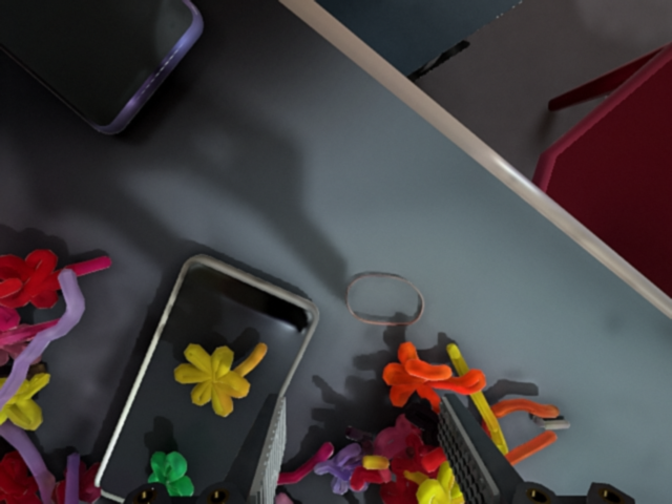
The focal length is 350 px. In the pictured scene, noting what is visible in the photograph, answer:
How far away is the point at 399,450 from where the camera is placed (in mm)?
213

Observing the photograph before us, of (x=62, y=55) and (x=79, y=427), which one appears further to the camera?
(x=79, y=427)

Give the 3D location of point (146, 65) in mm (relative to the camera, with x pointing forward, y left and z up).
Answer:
(179, 97, 95)

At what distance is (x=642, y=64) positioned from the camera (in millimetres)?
637

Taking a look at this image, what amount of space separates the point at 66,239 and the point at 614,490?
26.5cm

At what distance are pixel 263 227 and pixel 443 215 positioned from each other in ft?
0.346

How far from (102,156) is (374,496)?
267 millimetres

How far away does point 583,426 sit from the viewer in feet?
0.751

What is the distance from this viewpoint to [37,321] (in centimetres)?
20.8

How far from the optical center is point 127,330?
210 millimetres

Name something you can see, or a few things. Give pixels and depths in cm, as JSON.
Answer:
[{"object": "red flower", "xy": [33, 278], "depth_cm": 18.4}, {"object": "yellow flower", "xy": [234, 383], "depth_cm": 18.1}, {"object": "orange flower", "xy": [439, 377], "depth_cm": 19.1}]

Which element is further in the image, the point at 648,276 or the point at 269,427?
the point at 648,276

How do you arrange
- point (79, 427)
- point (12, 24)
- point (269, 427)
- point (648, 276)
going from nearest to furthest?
point (269, 427) < point (12, 24) < point (79, 427) < point (648, 276)

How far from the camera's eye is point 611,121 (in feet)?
1.652

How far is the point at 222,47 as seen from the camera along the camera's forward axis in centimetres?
18.7

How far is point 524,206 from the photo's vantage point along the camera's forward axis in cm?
20.5

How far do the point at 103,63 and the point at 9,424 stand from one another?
0.686 ft

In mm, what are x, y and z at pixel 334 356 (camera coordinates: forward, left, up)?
(216, 1, -64)
